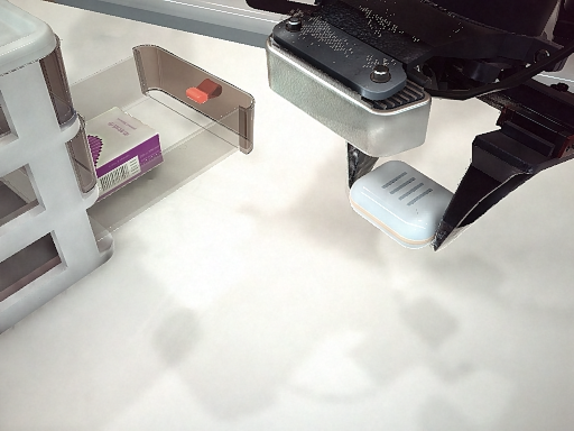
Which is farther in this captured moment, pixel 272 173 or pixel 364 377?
pixel 272 173

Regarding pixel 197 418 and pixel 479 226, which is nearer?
pixel 197 418

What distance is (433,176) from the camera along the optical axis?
45.7 centimetres

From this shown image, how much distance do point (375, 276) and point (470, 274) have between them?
0.205 ft

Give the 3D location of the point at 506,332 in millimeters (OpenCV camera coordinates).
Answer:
(131, 70, 355)

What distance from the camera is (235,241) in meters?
0.41

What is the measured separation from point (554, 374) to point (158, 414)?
0.22 meters

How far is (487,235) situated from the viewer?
0.41m

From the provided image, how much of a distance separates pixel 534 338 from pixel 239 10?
18.84 inches

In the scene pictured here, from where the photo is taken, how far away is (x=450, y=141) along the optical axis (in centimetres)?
48.8

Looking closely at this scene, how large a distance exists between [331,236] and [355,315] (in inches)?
2.68

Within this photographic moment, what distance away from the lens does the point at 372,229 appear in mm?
416

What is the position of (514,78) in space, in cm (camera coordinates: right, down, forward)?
(8.1, -4.9, 21.1)

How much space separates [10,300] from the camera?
1.145 ft

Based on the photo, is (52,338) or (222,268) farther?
(222,268)

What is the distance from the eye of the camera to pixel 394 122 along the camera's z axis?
0.21 m

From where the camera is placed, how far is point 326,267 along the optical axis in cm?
39.0
